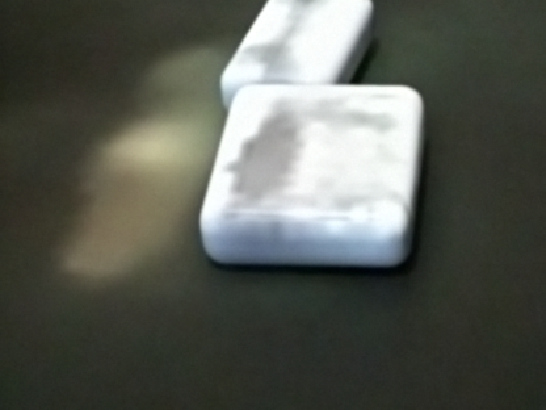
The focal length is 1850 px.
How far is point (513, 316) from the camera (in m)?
0.303
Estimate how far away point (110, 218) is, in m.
0.332
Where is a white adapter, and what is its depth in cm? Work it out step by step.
Position in the image: (319, 201)
Opposite edges: (227, 119), (423, 142)
Size in the image = sqrt((423 - 227)^2 + (142 - 119)^2) = 197 px
Actual size ≈ 3.6 cm
Depth = focal length * actual size / size in the image = 1850 * 3.6 / 197 = 33.8 cm
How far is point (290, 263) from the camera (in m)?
0.315
